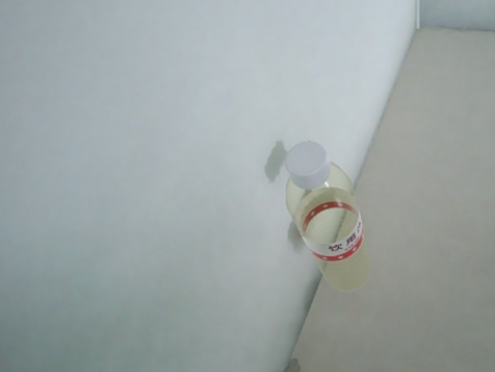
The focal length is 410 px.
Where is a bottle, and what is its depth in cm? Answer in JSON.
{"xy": [312, 193], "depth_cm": 30.0}
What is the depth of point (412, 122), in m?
0.562
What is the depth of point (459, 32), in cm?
63.3
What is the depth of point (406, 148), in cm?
54.2
